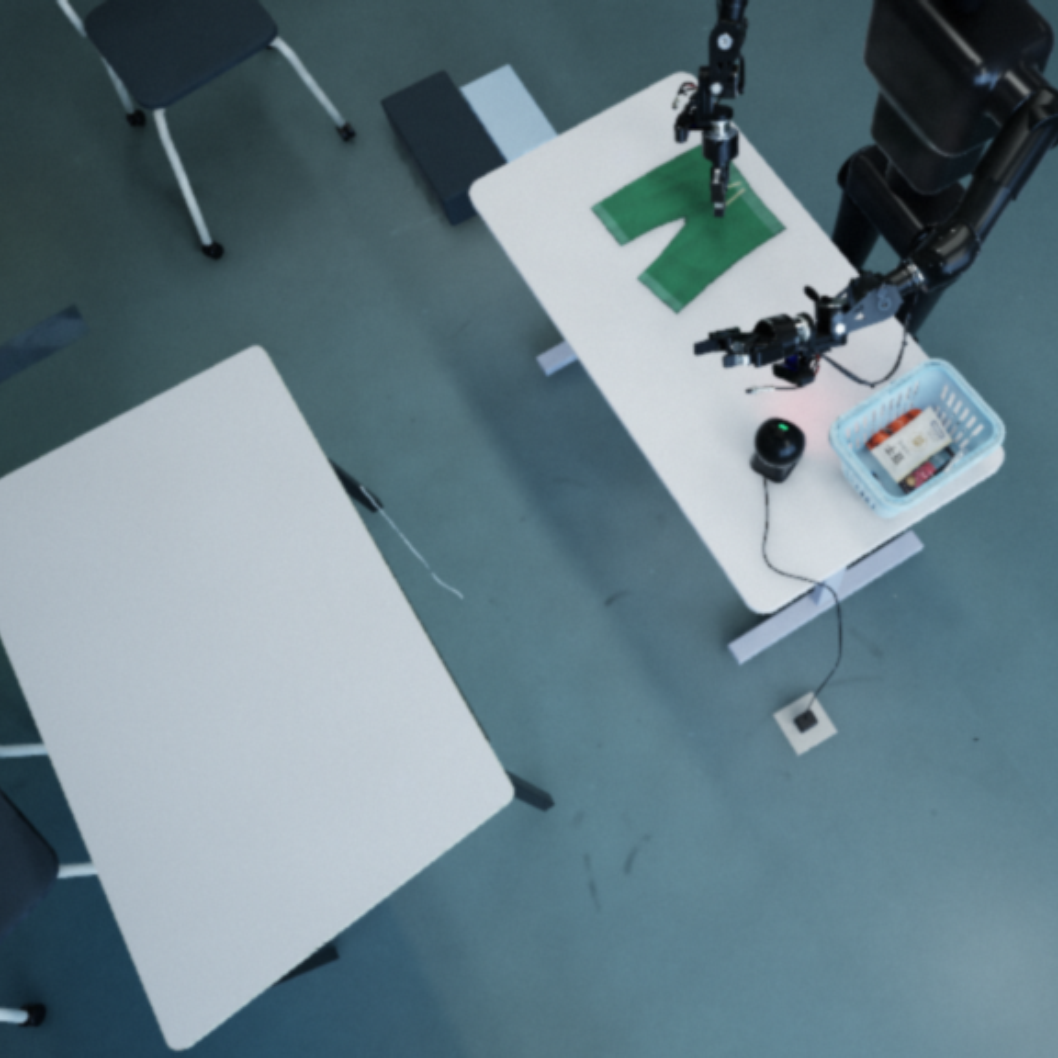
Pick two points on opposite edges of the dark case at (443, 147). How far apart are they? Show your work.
Actual size ≈ 23.7 cm
Edge pixels: (415, 165), (481, 125)
Apparent size = √((481 - 415)² + (165 - 125)²) = 77 px
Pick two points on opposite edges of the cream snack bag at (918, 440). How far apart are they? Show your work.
Actual size ≈ 14.8 cm
Edge pixels: (883, 467), (942, 423)
Apparent size = √((942 - 883)² + (467 - 423)²) = 74 px
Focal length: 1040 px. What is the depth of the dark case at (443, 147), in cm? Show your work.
Distance from the camera = focal length · actual size / apparent size = 1040 · 23.7 / 77 = 320.1 cm
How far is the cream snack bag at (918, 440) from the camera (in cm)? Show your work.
Distance from the camera = focal length · actual size / apparent size = 1040 · 14.8 / 74 = 208.0 cm
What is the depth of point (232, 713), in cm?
196.8
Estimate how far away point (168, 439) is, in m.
2.176
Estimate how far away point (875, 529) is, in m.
2.018
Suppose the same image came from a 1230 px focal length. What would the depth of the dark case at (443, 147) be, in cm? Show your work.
Distance from the camera = focal length · actual size / apparent size = 1230 · 23.7 / 77 = 378.6 cm
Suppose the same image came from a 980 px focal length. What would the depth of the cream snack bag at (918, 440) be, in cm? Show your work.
Distance from the camera = focal length · actual size / apparent size = 980 · 14.8 / 74 = 196.0 cm
